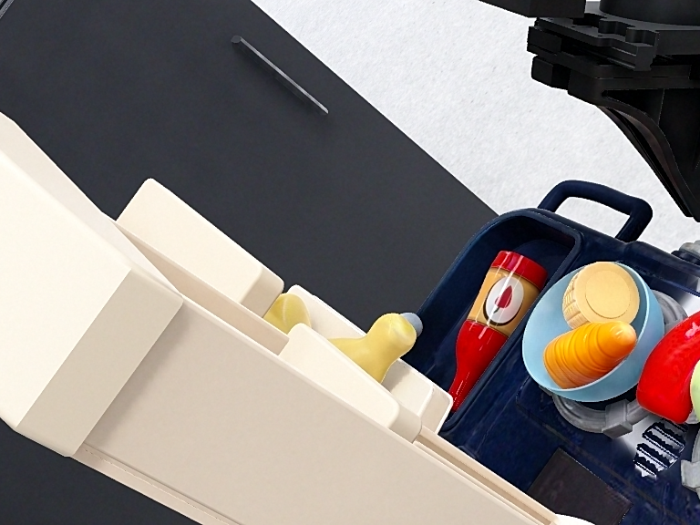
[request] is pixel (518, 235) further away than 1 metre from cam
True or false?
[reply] False.
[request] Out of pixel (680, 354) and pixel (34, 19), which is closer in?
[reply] pixel (680, 354)
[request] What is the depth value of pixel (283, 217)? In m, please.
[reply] 1.330
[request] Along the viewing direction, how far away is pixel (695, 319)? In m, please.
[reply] 0.508
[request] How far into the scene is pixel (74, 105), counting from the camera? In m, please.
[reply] 1.178
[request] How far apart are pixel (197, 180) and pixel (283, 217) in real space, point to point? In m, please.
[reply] 0.122
